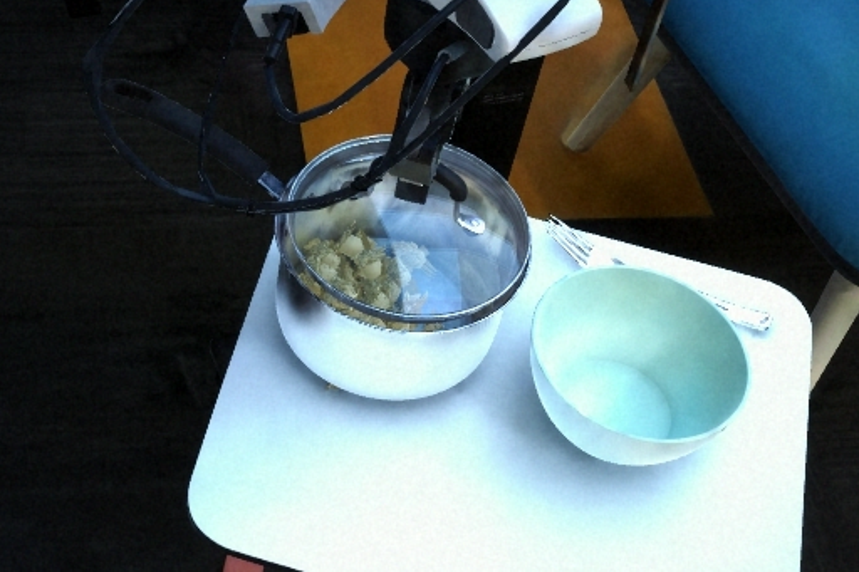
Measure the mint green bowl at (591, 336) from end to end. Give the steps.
Real size ≈ 15.3 cm
Opposite edges: (532, 364), (751, 364)
Apparent size = 751 - 532 = 219 px
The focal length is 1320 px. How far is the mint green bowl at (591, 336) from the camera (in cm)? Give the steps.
Distance from the camera = focal length * real size / apparent size = 1320 * 15.3 / 219 = 92.2 cm
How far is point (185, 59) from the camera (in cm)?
207.5
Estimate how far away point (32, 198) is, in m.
1.84
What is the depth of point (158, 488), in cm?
156.6
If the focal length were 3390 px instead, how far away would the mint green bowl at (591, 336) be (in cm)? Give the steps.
Distance from the camera = focal length * real size / apparent size = 3390 * 15.3 / 219 = 236.8 cm
